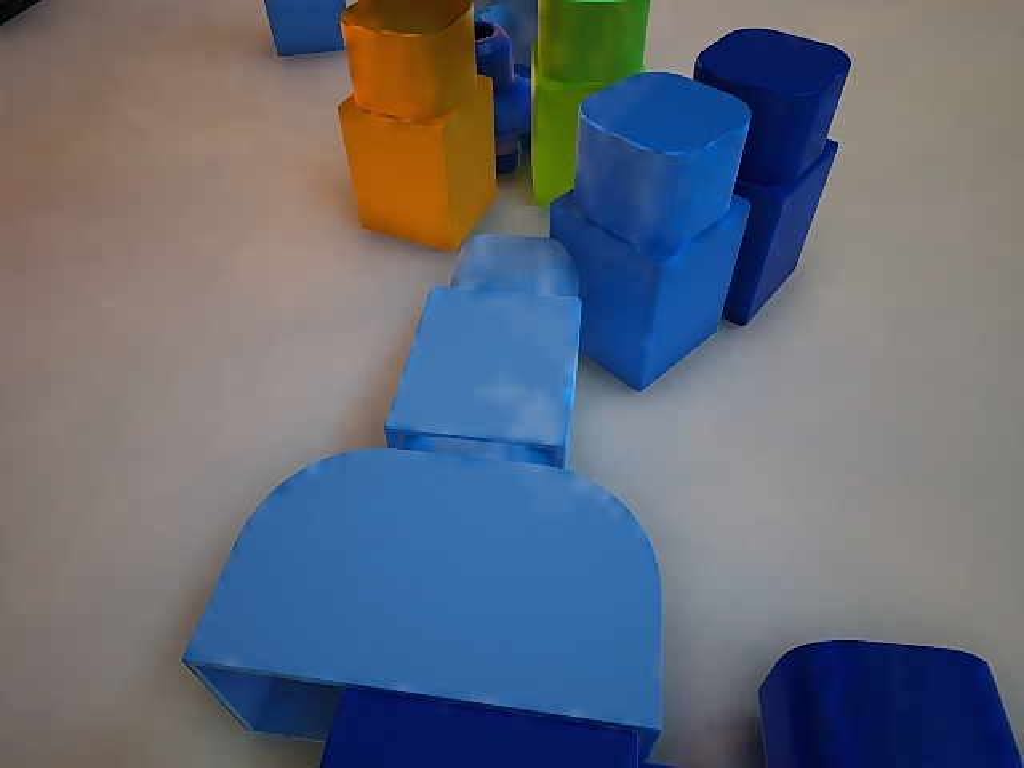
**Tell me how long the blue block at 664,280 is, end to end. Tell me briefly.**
Maybe 6.4 cm.

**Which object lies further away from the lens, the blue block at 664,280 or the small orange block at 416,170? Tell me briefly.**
Farther: the small orange block

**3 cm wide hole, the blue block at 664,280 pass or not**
no

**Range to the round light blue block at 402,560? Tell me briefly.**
Roughly 10.2 cm.

